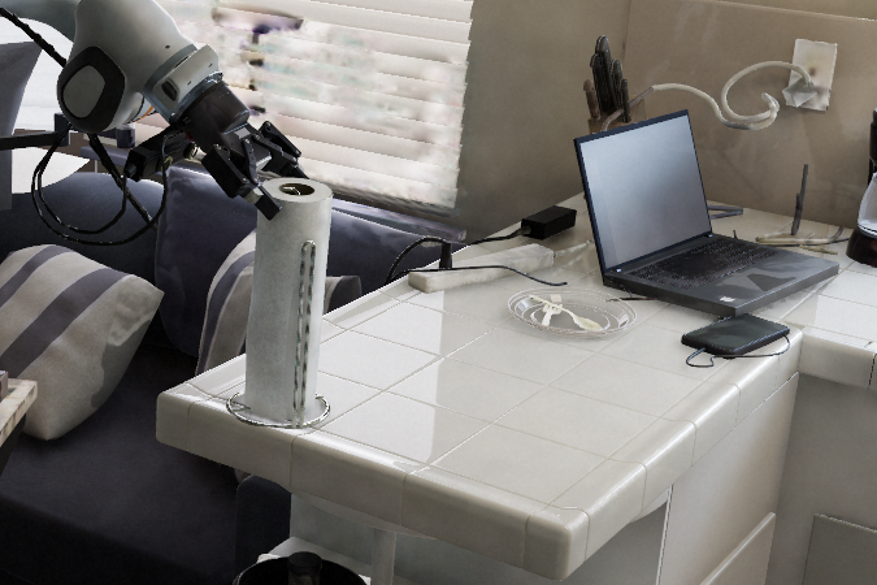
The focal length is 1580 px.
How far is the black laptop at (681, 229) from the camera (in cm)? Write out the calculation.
Physical size ~ 37.1 cm
Endpoints: (588, 135), (759, 308)
Size in the image = sqrt((759 - 588)**2 + (308 - 135)**2) = 243 px
Depth = focal length * physical size / size in the image = 1580 * 37.1 / 243 = 241.2 cm
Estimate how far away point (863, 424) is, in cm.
225.3
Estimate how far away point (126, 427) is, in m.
3.095
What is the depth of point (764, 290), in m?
2.358
